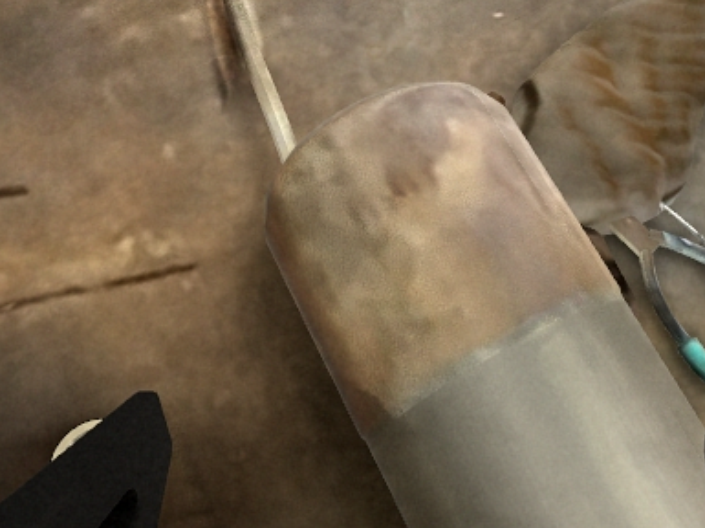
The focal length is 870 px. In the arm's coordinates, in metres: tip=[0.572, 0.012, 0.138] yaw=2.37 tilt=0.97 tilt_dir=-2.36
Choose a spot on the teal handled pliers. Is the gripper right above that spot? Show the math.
Teal handled pliers: at (704, 363)
Spot straight below the gripper: (443, 486)
Gap right in the picture ≈ 0.136 m
Gap up in the picture ≈ 0.067 m
Picture right, in the arm's axes = (cos(yaw), sin(yaw)) = (cos(2.37), sin(2.37)) = (-0.717, 0.697)
Picture up, in the arm's axes = (-sin(yaw), cos(yaw)) = (-0.697, -0.717)
Move = gap right × picture right + gap up × picture up = 0.136 × (-0.717, 0.697) + 0.067 × (-0.697, -0.717) = (-0.144, 0.047) m
Goal = tip + move = (0.572, 0.012) + (-0.144, 0.047) = (0.428, 0.059) m
Length of the move = √((-0.144)² + 0.047²) = 0.151 m
Lined up (within 0.02 m)? 0.151 ≥ 0.02, so no
